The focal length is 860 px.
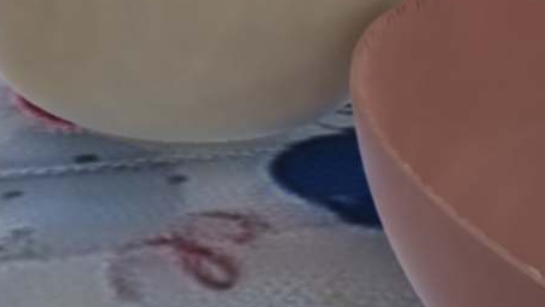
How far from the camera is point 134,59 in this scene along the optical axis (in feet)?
0.51

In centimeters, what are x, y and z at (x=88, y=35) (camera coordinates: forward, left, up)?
(15.4, 3.3, 2.1)

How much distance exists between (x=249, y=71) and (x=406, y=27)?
0.107 ft

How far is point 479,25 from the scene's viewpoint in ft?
0.61

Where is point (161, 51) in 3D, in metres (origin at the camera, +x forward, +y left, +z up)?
(0.153, 0.020, 0.018)

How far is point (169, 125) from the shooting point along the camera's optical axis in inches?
6.48

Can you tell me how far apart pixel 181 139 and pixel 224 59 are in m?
0.02

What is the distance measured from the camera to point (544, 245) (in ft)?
0.49

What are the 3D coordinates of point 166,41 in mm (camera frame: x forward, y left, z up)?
(152, 19, 20)

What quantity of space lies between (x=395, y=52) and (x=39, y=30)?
67 mm

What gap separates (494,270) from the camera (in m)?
0.09

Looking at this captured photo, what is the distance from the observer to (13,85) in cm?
17.5

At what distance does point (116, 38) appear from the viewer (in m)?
0.15

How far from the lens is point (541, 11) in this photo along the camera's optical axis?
0.645ft

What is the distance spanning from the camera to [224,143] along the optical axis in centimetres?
18.2
